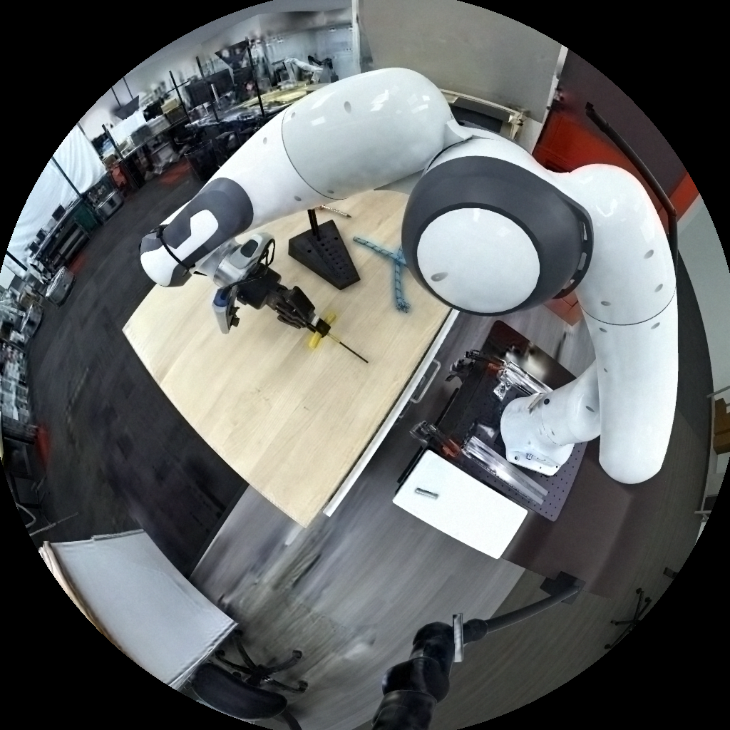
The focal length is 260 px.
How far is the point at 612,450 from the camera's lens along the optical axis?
189 mm

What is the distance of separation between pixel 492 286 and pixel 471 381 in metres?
0.568

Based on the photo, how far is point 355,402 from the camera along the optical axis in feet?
1.608

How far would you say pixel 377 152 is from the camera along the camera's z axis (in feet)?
0.432

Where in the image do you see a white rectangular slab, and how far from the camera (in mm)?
(435, 492), 537 mm

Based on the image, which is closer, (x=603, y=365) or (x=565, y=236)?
(x=565, y=236)

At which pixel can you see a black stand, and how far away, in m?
(335, 256), 0.584 m

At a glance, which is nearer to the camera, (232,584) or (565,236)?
(565,236)

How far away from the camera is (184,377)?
51.4 centimetres

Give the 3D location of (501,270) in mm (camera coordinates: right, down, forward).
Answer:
(66, -46, 108)

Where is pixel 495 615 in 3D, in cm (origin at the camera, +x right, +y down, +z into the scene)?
(76.9, 147.2, 86.7)

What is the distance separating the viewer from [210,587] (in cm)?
94.9

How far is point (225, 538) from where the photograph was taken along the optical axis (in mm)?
1082

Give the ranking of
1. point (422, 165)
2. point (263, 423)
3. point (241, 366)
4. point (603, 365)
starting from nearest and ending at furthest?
point (422, 165) < point (603, 365) < point (263, 423) < point (241, 366)

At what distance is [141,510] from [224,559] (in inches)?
28.65

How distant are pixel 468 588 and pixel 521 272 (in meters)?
1.605

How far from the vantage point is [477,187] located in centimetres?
9.1

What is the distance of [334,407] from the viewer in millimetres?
487

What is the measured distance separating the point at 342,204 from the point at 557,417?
797 mm
